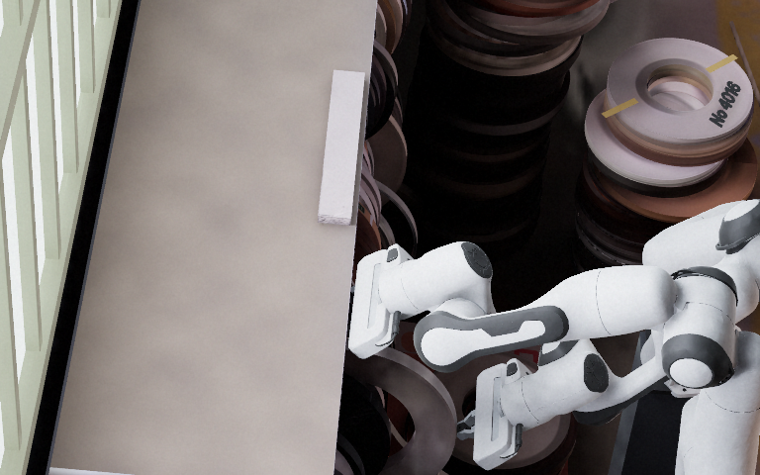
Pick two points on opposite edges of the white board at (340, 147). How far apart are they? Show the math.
Actual size ≈ 5.8 cm
Endpoints: (325, 146), (358, 149)
Size in the image = √((358 - 325)² + (149 - 146)²) = 33 px
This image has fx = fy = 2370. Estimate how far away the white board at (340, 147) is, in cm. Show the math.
Depth = focal length · actual size / size in the image = 2370 · 5.8 / 33 = 416.5 cm
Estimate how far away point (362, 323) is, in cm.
394.0
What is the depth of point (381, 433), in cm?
413.6
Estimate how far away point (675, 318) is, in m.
3.762
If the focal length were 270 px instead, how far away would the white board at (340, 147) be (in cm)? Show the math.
Depth = focal length · actual size / size in the image = 270 · 5.8 / 33 = 47.5 cm
